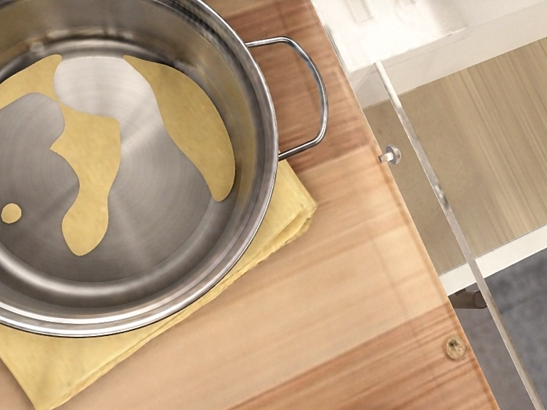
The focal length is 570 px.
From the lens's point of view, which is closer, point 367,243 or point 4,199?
point 4,199

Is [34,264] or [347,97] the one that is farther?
[347,97]

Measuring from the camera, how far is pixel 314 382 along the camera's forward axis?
0.595 ft

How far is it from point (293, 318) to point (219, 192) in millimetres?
47

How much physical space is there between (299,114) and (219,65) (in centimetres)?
4.0

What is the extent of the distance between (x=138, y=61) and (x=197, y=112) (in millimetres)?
25

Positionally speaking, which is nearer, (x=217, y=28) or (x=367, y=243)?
(x=217, y=28)

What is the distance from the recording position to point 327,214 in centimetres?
19.2

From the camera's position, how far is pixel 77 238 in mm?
169

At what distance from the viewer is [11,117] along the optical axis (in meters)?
0.173

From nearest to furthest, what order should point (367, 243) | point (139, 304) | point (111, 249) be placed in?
point (139, 304), point (111, 249), point (367, 243)

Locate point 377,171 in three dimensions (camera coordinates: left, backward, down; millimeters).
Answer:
(-36, -197, -12)

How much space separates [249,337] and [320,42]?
105 millimetres

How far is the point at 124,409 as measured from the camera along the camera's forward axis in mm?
172

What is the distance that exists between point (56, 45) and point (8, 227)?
0.190ft

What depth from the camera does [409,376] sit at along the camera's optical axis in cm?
18.6

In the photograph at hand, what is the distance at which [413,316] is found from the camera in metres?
0.190

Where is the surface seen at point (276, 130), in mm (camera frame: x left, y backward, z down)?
(-1, -153, -20)

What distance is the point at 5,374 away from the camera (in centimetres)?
16.9

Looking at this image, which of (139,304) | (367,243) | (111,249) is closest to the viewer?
(139,304)

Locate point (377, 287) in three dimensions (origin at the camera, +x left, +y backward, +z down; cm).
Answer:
(-3.5, -19.0, 2.8)

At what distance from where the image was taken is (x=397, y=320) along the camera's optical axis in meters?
0.189

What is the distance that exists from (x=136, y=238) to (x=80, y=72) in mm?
55
